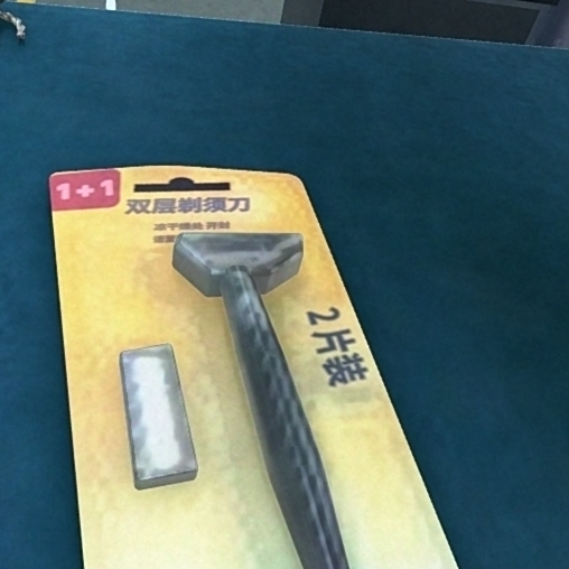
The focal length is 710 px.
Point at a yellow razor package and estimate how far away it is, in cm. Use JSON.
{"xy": [295, 537], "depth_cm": 17.2}
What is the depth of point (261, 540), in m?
0.18
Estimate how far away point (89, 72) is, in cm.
32.0
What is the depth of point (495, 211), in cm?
29.7
